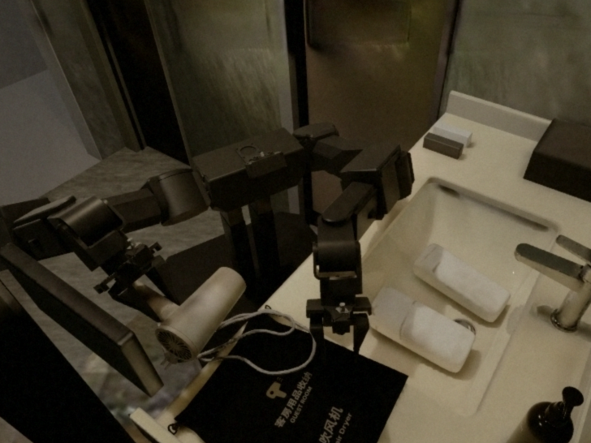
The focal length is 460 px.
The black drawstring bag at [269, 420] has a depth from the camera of 70.8 cm.
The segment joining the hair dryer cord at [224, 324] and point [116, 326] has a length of 47.2 cm.
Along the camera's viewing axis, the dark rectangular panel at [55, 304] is 42.6 cm out.
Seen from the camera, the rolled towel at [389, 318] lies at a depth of 92.2 cm.
